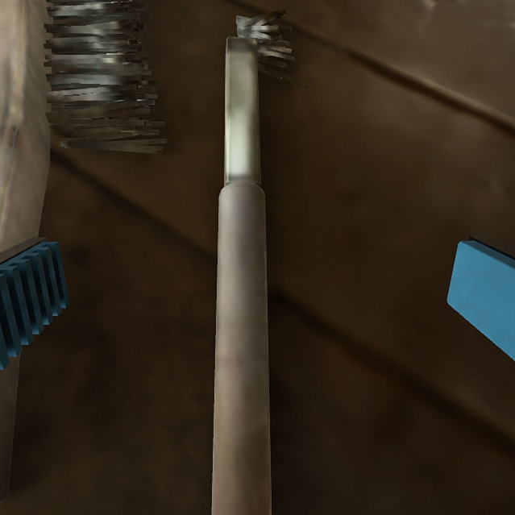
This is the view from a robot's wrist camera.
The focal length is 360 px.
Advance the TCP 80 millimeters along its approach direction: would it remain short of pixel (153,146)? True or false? False
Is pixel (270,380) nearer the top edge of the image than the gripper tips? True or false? False
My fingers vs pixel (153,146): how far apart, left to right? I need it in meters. Left: 0.037 meters
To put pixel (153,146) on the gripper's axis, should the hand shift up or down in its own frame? Up
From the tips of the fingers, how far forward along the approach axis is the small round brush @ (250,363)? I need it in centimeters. 0.6 centimeters
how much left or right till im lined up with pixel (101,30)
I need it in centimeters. Left: 5.7 centimeters
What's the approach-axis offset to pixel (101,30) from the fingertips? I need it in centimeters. 7.5 centimeters
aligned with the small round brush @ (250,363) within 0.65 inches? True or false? False
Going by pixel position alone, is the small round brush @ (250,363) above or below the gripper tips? Below
